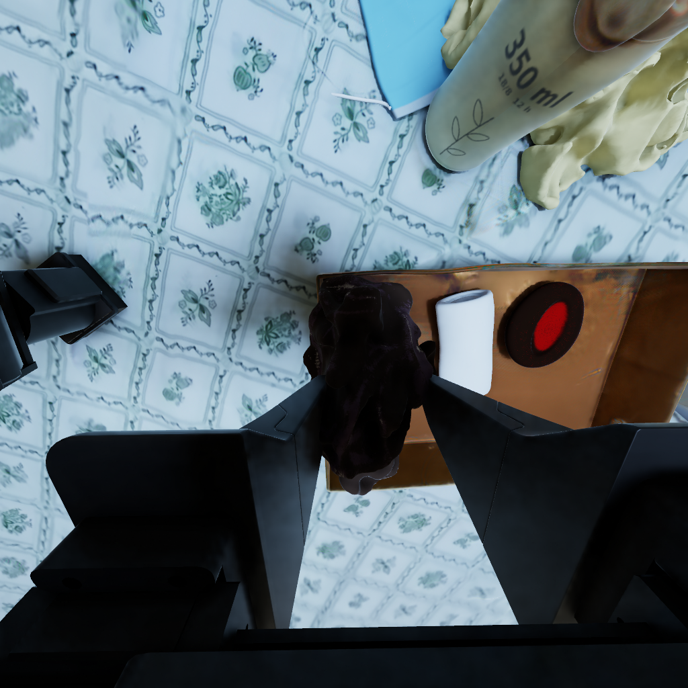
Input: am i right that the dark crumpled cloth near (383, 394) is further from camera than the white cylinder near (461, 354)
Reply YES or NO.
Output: NO.
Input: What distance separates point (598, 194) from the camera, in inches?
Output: 9.5 inches.
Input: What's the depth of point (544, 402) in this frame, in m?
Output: 0.309 meters.
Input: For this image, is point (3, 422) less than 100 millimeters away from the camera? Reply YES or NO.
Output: NO.
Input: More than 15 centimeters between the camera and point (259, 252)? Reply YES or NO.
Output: YES.
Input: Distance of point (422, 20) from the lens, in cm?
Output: 19.8 centimeters.
